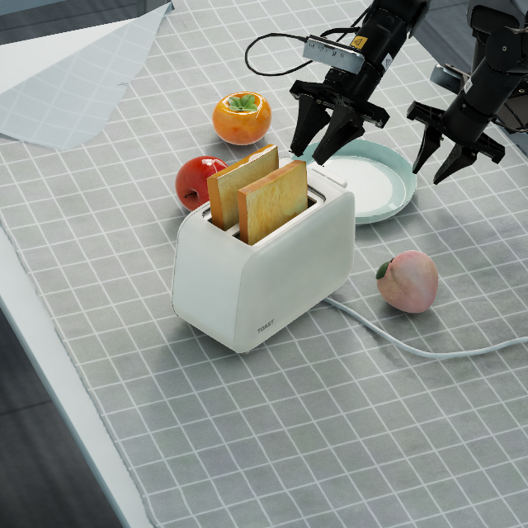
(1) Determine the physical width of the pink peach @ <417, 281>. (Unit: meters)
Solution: 0.08m.
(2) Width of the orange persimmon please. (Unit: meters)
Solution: 0.09m.
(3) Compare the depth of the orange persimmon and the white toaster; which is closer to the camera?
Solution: The white toaster.
